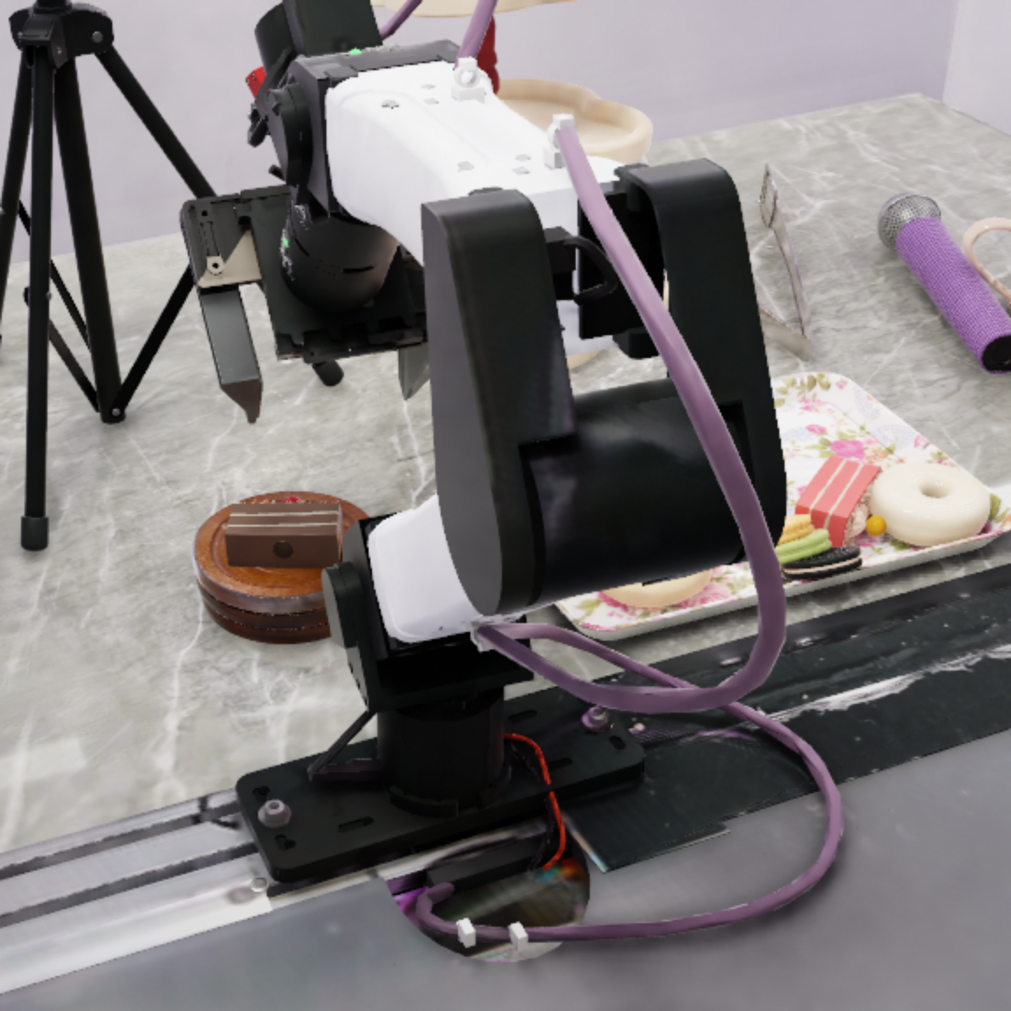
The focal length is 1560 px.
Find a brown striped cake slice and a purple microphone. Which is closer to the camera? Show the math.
Brown striped cake slice: pixel (276, 546), depth ≈ 90.6 cm
Purple microphone: pixel (969, 316), depth ≈ 113.6 cm
Depths: 90.6 < 113.6
Answer: brown striped cake slice
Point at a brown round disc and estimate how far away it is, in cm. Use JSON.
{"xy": [272, 583], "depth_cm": 90.2}
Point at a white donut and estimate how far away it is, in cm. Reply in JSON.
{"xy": [934, 504], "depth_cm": 93.4}
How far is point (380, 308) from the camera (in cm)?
81.2
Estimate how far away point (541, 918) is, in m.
0.738
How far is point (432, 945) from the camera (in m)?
0.709
